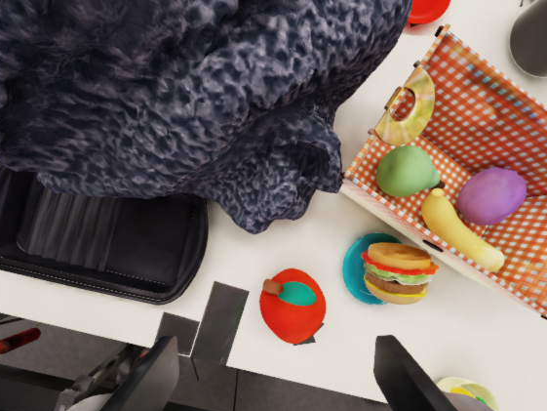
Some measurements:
Q1. The red toy fruit at pixel (287, 315) within 90 millimetres of the fingers' ends?
A1. nope

Q2. The green toy pear at pixel (410, 160) within 200 millimetres of the fingers' ends?
A2. nope

Q3. The purple toy at pixel (487, 205) within 200 millimetres of the fingers' ends?
A3. nope

